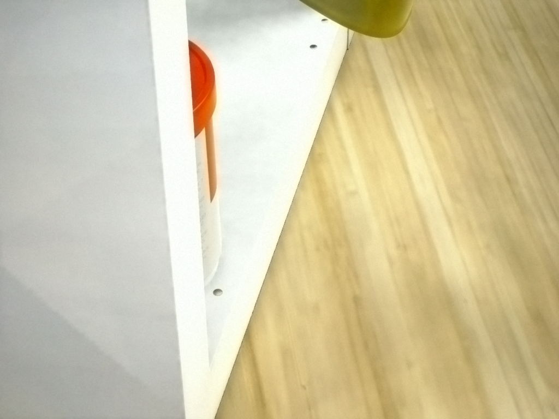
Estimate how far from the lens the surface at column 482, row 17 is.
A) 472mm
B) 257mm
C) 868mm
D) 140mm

C

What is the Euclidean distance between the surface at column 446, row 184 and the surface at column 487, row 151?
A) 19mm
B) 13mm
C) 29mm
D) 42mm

D

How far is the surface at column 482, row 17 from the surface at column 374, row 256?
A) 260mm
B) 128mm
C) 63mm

A

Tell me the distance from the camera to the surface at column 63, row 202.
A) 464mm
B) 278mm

A

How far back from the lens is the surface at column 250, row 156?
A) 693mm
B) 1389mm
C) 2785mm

A

